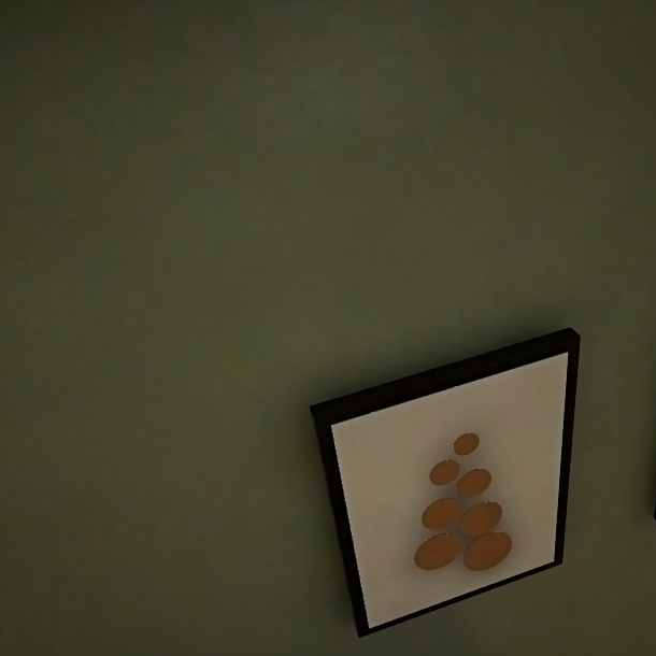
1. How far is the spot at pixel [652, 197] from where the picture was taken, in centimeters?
around 85.8 cm
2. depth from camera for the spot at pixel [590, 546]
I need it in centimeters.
around 122.2 cm
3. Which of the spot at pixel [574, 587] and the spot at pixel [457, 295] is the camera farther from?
the spot at pixel [574, 587]
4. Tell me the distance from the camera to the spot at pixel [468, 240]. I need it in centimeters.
around 81.2 cm
